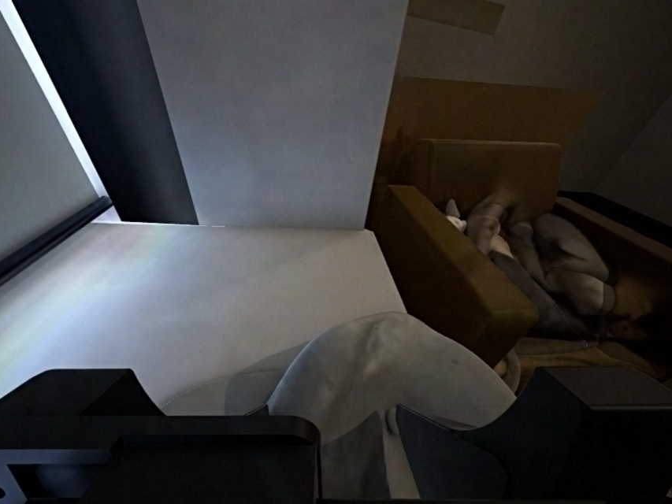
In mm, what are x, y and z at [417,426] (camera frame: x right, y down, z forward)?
(35, 77, 110)

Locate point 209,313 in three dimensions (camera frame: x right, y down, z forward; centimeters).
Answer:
(-13.1, 6.2, 24.2)

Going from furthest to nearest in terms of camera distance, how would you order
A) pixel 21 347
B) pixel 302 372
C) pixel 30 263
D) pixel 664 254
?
pixel 664 254 → pixel 30 263 → pixel 21 347 → pixel 302 372

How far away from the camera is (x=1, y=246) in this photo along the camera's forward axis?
0.668 feet

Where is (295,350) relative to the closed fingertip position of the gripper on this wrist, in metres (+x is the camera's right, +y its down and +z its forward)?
(-0.036, -0.002, 0.080)

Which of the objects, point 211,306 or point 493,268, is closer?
point 211,306

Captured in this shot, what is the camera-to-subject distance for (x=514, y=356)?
64.7cm

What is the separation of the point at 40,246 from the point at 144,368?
0.174 metres

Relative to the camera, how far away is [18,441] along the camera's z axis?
3.3 cm

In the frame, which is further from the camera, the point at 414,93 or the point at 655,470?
the point at 414,93

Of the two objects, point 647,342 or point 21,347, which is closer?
point 21,347

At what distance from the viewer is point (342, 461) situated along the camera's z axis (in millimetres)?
117

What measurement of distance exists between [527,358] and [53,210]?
0.959 m

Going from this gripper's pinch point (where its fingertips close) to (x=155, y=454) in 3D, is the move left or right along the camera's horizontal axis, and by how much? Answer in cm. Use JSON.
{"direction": "left", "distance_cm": 2.2}

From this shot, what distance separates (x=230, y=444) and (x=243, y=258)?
0.301 m

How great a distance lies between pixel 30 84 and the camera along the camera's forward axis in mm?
224

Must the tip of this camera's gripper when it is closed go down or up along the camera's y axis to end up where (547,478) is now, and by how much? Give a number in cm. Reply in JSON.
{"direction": "up", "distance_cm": 4.8}

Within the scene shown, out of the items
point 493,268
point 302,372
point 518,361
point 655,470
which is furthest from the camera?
point 518,361

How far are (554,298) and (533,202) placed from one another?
1.211 feet

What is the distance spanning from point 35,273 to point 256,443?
1.281 feet

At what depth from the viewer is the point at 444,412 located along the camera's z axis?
0.159 metres

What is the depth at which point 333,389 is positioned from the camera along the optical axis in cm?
13.6

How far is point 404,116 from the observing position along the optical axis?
95.8cm

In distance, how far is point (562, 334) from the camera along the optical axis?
0.694 metres

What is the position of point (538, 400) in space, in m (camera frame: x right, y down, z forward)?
(0.040, 0.030, 0.051)

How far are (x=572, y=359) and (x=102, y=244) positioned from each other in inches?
41.17

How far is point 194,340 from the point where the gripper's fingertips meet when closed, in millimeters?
149
